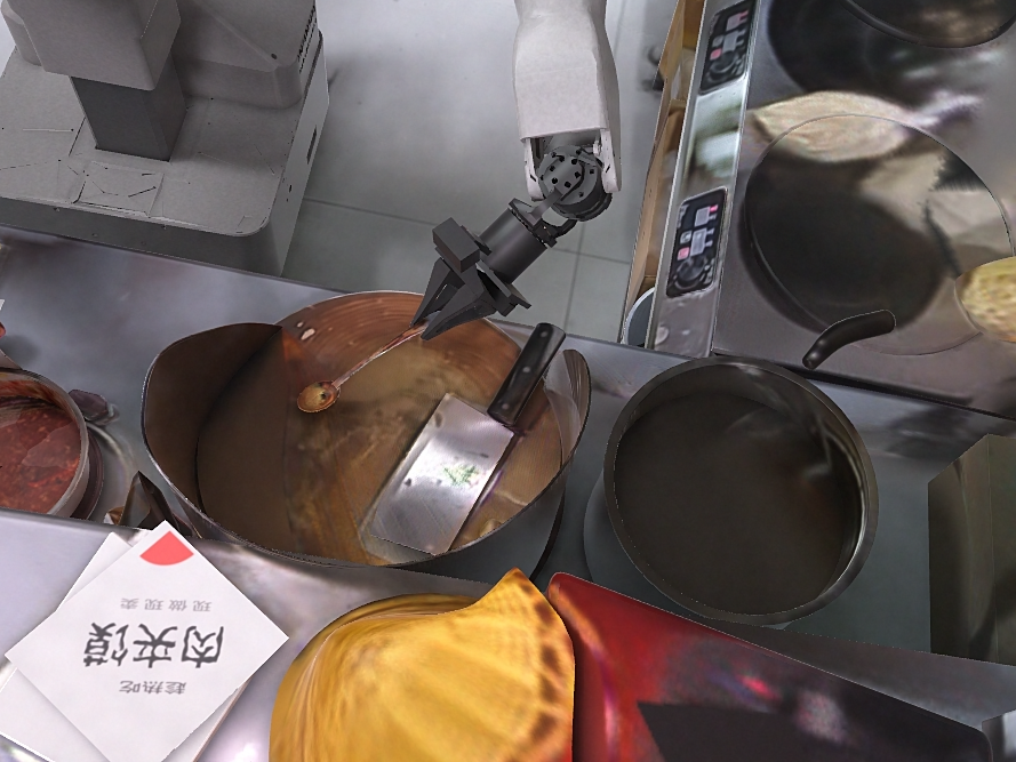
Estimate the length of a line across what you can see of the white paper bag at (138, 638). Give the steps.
Actual span ≈ 12.0 cm
Edge pixels: (86, 585), (211, 712)
Span in the image = sqrt((211 - 86)^2 + (712 - 585)^2) = 178 px
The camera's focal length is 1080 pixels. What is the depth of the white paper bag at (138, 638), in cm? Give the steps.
Depth = focal length * actual span / span in the image = 1080 * 12.0 / 178 = 72.8 cm
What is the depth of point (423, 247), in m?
2.165
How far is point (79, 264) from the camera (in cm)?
117.6
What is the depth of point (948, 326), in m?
1.348
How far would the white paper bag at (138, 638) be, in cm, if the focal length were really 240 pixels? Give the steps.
Depth = focal length * actual span / span in the image = 240 * 12.0 / 178 = 16.2 cm
